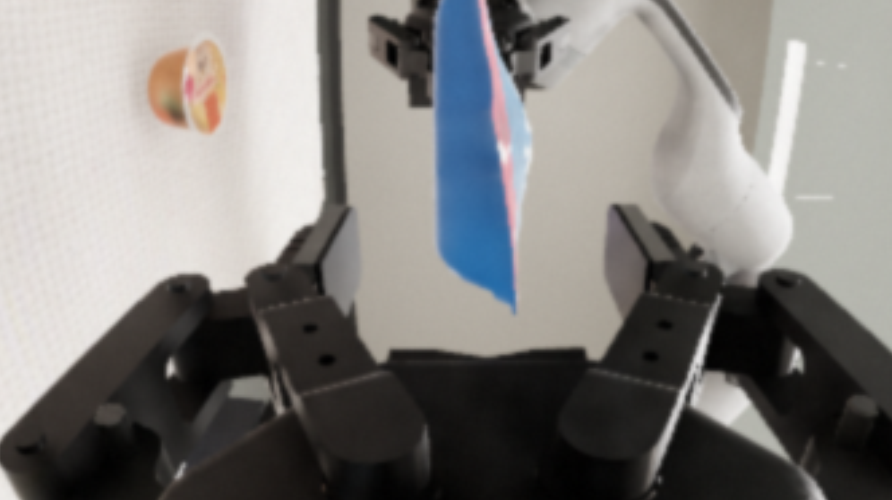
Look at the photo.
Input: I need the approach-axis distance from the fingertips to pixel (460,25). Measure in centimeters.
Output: About 3.0 cm, forward only.
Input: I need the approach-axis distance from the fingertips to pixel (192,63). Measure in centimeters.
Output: About 27.4 cm, forward only.
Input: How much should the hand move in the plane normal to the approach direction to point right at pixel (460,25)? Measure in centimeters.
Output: Move the gripper 0.6 cm left and 5.3 cm up.
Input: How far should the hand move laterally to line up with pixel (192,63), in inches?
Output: It comes to 8.5 in left.
